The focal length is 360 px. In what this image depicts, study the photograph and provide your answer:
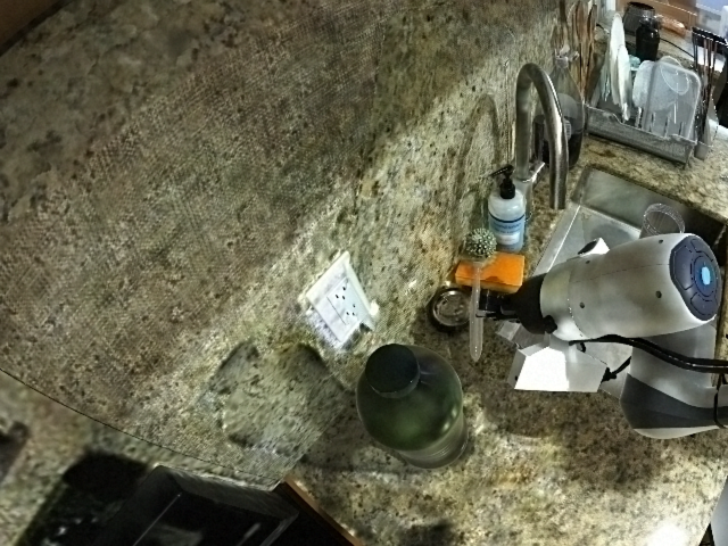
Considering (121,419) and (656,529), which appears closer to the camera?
(121,419)

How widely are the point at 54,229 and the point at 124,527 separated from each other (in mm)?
299

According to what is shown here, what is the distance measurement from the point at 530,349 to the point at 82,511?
503 millimetres

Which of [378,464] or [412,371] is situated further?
[378,464]

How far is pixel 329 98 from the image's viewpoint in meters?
0.290

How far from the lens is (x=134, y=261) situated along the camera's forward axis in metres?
0.219

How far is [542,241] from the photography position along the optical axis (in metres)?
0.629

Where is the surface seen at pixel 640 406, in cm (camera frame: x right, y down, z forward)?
(25.3, 12.2, 24.7)

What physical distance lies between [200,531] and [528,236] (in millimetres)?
696

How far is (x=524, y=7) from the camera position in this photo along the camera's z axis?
1.578ft

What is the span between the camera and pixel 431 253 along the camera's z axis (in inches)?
21.82

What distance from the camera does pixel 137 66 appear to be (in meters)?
0.165

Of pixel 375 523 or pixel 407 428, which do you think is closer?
pixel 407 428

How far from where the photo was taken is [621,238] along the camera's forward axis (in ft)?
2.450

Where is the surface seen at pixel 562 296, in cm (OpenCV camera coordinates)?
(19.4, 2.3, 31.6)

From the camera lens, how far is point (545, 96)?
33.7 centimetres

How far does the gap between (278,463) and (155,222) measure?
0.401 m
